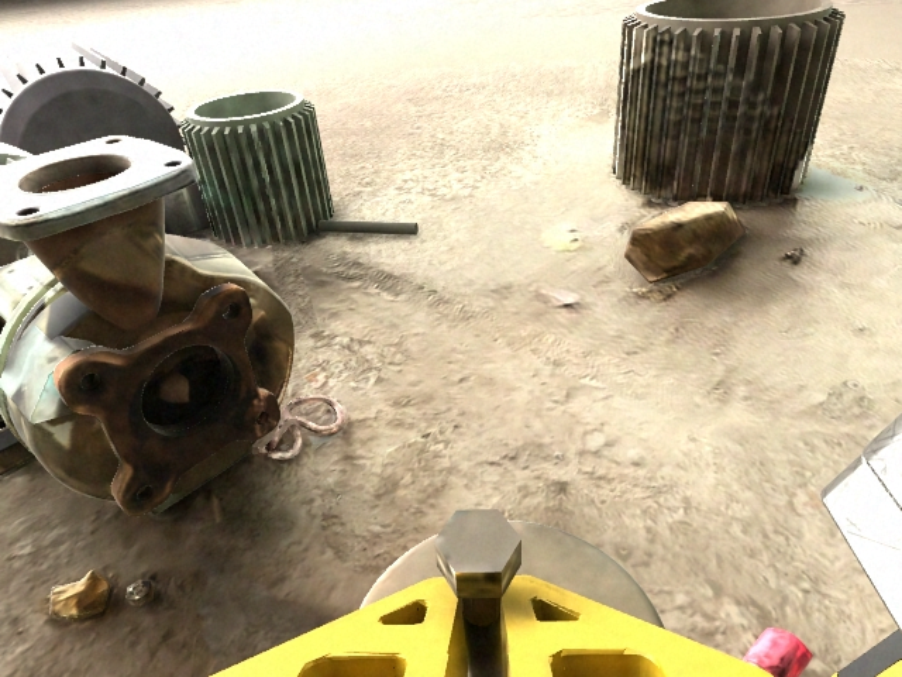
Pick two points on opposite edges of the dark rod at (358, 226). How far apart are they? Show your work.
True span ~ 18.8 cm
Opposite edges: (318, 225), (418, 229)
Apparent span = sqrt((418 - 318)**2 + (229 - 225)**2) = 100 px
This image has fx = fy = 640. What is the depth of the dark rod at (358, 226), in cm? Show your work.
Distance from the camera = focal length * true span / apparent span = 640 * 18.8 / 100 = 120.3 cm
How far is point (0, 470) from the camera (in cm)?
69.5
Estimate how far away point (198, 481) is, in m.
0.64
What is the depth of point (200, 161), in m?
1.07
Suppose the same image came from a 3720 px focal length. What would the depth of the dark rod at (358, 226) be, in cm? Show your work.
Distance from the camera = focal length * true span / apparent span = 3720 * 18.8 / 100 = 699.4 cm
